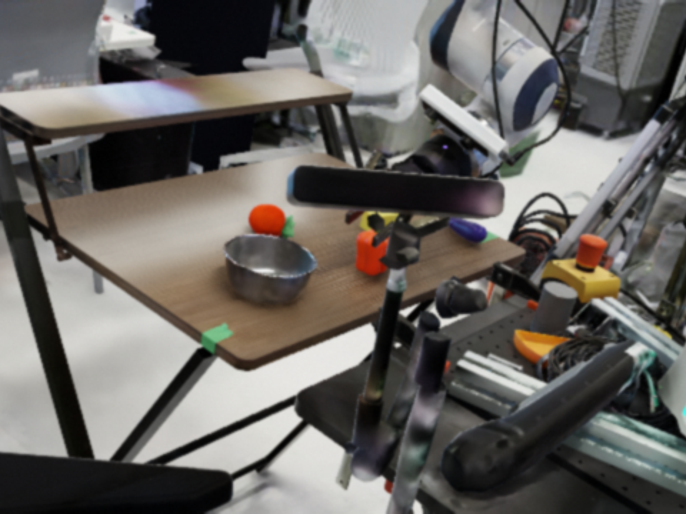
How distant is the spot at pixel (643, 410) from the red tomato at (260, 214), in m? Number only. -> 0.57
How distant is the gray cylinder at (549, 323) from the purple eggplant at (463, 227), in m? Number only. -> 0.32
How distant is the silver bowl at (270, 270) from the spot at pixel (35, 144), in m? Number only. -> 0.34
How distant is the spot at pixel (622, 164) from the spot at pixel (542, 410), in m? Number only. -> 1.28
How distant is the spot at pixel (443, 506) from the spot at pixel (57, 271), in m? Number only. -> 1.94
The spot at pixel (622, 164) nearer to the lens than the silver bowl at (270, 270)? Return a boolean. -> false
